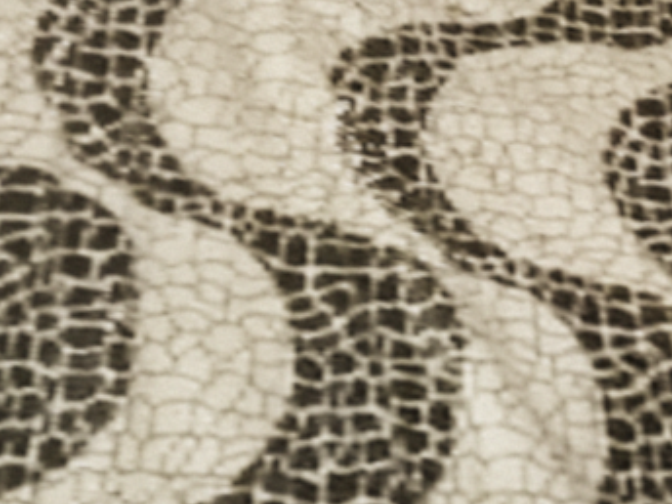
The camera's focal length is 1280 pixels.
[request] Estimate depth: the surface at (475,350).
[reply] 28.2 centimeters
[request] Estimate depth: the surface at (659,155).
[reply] 32.5 centimeters
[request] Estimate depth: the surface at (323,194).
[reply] 29.7 centimeters
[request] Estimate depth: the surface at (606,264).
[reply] 30.2 centimeters
